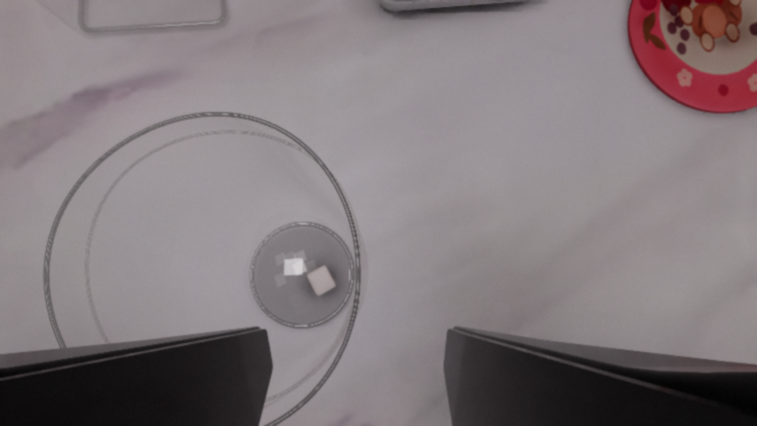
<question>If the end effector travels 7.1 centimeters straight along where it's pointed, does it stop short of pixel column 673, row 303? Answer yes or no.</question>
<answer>Yes</answer>
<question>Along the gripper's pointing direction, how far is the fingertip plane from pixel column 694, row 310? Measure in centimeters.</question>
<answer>Approx. 13.4 centimeters.</answer>
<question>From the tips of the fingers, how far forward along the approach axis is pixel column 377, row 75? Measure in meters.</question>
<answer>Around 0.232 meters forward.</answer>
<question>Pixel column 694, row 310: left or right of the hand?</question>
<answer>Right, I think.</answer>
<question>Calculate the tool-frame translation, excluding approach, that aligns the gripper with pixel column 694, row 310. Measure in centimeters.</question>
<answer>The in-plane displacement from the gripper axis to pixel column 694, row 310 amounts to 19.2 centimeters right and 11.4 centimeters down.</answer>
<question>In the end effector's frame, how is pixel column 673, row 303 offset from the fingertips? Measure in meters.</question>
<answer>It's 0.180 meters right, 0.111 meters down and 0.137 meters forward in the gripper's frame.</answer>
